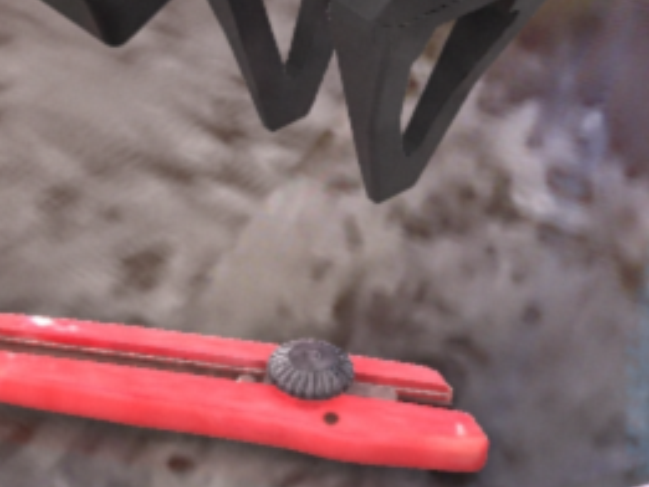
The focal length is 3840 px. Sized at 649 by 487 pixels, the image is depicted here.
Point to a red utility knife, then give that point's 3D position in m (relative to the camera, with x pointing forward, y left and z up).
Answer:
(125,373), at (0.984, 0.051, -0.033)

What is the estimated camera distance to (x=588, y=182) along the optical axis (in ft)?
3.594

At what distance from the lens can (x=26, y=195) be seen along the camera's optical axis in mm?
1064

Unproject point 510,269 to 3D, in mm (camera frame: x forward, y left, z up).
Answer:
(1059, -51, -7)

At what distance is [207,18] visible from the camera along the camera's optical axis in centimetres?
114.4

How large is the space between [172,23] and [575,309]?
169mm

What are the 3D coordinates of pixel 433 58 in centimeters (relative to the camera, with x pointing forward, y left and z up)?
(113.9, -3.2, 5.5)

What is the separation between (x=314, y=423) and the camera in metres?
0.978

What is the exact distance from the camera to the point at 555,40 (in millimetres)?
1153

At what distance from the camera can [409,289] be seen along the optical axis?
3.434 ft

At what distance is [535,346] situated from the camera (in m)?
1.032

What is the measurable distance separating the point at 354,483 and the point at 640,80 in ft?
0.697

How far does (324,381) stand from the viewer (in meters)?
0.981
